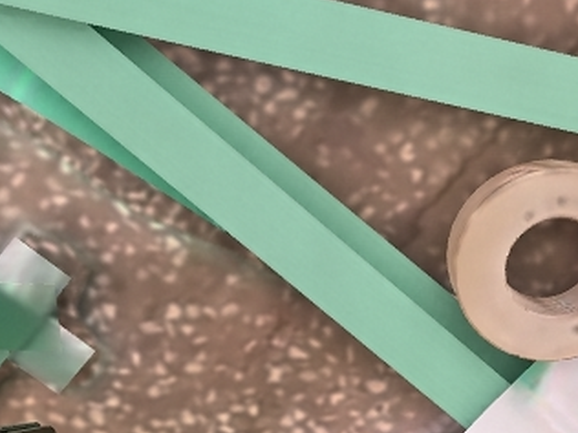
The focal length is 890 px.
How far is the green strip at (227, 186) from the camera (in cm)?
19.3
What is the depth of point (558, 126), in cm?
19.2
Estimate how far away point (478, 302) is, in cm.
19.8
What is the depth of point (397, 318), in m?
0.205
